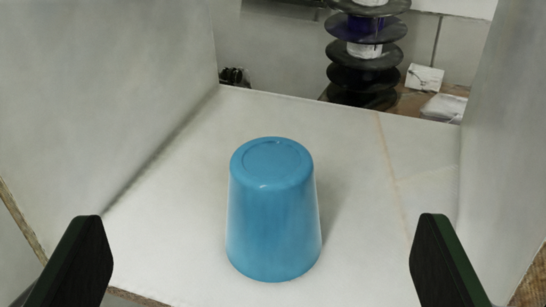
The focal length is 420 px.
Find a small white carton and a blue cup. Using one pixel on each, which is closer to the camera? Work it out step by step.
Small white carton: at (432, 83), depth ≈ 121.9 cm
Blue cup: at (282, 252), depth ≈ 29.3 cm
Comparison: 29.3 < 121.9
Answer: blue cup
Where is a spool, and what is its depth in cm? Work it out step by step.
Position in the image: (369, 35)
Edges: (325, 20), (406, 26)
Size in the image = sqrt((406 - 325)^2 + (26 - 20)^2) = 81 px
Actual size ≈ 21.1 cm
Depth = focal length * actual size / size in the image = 420 * 21.1 / 81 = 109.4 cm
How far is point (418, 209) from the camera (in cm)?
36.3
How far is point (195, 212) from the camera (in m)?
0.36
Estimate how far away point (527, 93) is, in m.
0.22
